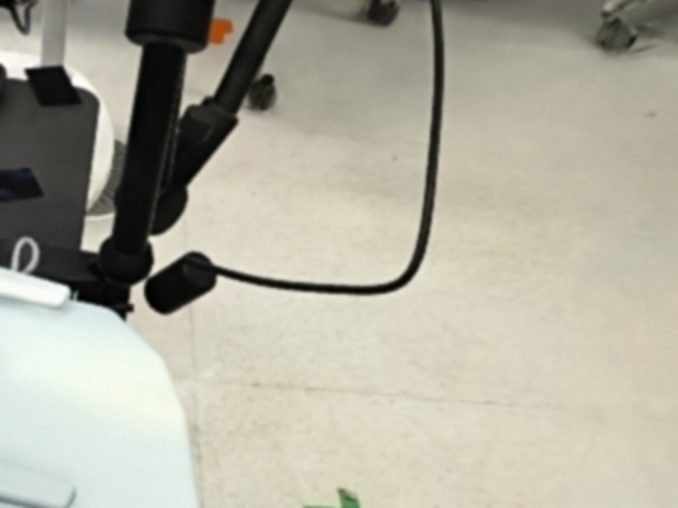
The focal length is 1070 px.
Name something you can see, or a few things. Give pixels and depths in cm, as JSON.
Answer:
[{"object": "pale u-shaped block", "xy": [53, 377], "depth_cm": 42.1}]

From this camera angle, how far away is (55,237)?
1.772ft

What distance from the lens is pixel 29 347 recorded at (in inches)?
16.90

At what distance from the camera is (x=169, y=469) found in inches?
15.88

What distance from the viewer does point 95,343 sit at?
17.37 inches

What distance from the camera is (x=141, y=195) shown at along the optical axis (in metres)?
0.471
